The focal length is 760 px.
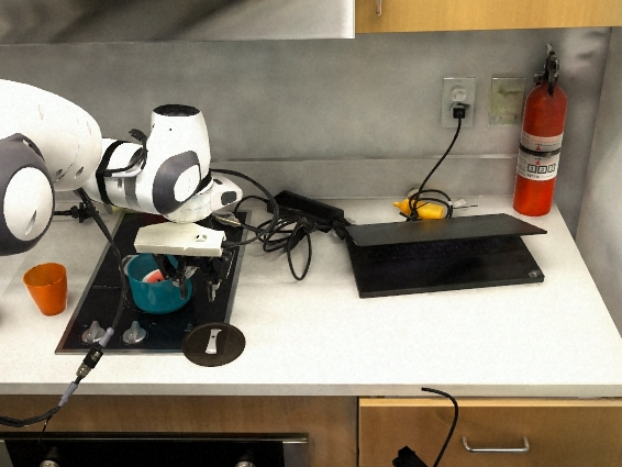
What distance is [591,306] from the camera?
139.9cm

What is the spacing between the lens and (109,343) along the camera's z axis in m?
1.344

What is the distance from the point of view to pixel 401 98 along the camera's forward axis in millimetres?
1650

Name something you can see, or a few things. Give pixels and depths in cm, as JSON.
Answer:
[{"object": "wall socket", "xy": [458, 91], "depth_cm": 163.3}, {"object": "fire extinguisher", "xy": [536, 165], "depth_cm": 160.4}, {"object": "orange cup", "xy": [51, 298], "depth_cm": 139.2}, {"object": "black laptop", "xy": [379, 251], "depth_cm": 155.0}]

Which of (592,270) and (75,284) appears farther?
(592,270)

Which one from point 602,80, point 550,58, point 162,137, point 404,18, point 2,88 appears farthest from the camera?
point 602,80

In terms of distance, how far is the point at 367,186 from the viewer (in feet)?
5.736

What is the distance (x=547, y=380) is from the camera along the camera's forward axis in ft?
4.059

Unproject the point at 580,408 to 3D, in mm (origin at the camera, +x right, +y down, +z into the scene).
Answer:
(441, 285, 1240)

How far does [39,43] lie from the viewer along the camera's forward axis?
1001 millimetres

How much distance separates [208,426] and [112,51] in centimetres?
81.8

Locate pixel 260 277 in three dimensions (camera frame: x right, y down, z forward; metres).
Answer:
(-0.100, 0.088, 1.510)

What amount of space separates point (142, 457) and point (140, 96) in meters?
0.776

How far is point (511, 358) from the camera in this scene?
128.4 centimetres

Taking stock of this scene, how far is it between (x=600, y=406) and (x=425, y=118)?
2.374 ft

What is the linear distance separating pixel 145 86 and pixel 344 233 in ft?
1.775

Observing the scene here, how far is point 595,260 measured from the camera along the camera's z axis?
1.639 metres

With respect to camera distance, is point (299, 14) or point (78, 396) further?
point (78, 396)
